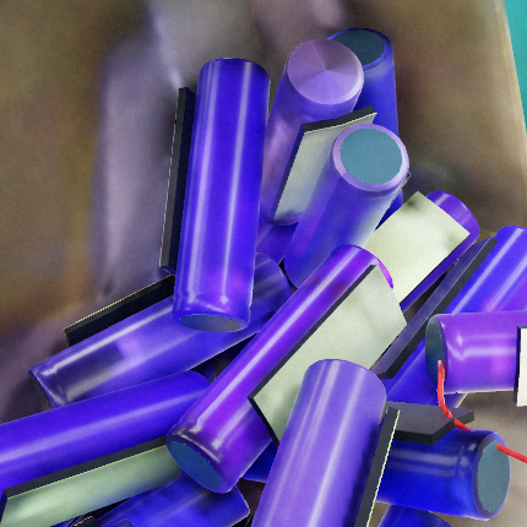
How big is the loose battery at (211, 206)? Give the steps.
Physical span ~ 6.9 cm
Edges: (201, 330), (224, 57)
Span in the image = sqrt((224 - 201)**2 + (330 - 57)**2) = 274 px
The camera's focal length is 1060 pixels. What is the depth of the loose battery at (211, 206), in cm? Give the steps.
Depth = focal length * physical span / span in the image = 1060 * 6.9 / 274 = 26.7 cm
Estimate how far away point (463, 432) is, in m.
0.226
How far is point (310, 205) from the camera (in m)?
0.265
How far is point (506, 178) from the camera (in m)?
0.283
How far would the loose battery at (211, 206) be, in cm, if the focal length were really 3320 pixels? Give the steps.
Depth = focal length * physical span / span in the image = 3320 * 6.9 / 274 = 83.6 cm
